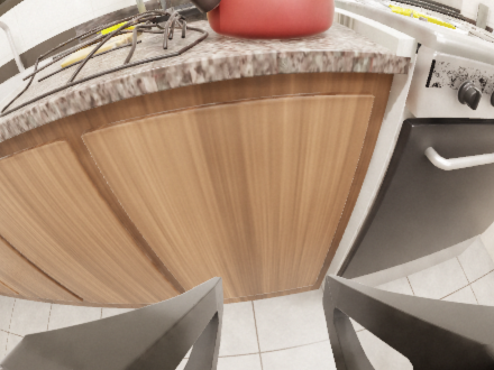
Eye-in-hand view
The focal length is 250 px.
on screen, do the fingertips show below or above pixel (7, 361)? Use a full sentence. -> In the picture, the fingertips are above pixel (7, 361).
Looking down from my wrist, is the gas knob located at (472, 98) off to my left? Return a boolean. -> false
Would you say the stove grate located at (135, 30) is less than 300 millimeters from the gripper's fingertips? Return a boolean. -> false
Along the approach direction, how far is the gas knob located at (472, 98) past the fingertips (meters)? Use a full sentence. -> Moving straight along its axis, the tool tip reaches the level of the gas knob located at (472, 98) after 0.174 meters.
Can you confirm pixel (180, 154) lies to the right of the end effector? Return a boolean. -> false
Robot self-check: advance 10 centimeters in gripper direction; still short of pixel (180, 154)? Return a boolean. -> true
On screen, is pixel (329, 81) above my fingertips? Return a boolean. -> True.
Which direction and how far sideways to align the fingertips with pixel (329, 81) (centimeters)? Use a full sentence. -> The sideways correction needed to align the end effector with pixel (329, 81) is 9.3 centimeters right.
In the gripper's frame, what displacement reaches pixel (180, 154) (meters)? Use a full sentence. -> Using the gripper's own axes, the move from the fingertips to pixel (180, 154) is 0.115 meters left, 0.036 meters up and 0.268 meters forward.
